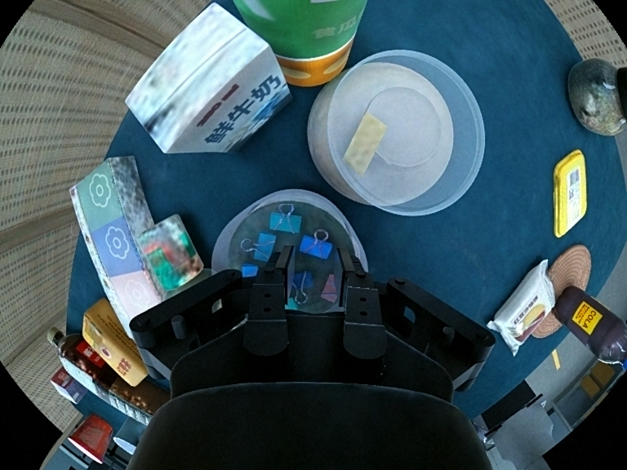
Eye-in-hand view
Question: The white snack packet at x=534, y=291 or the binder clip at x=308, y=245: which one is farther away from the camera?
Answer: white snack packet

Question: The binder clip at x=308, y=245 is how far from the white snack packet at x=534, y=291 (inches)? Digits only.
Answer: 11

Question: Point x=150, y=400: more than 5 inches from the lens or not? Write 1 for yes and 0 for no.
Answer: 1

Question: How far away does point x=280, y=102 sit from the point where this was shot (inches)? Digits only.
Answer: 6

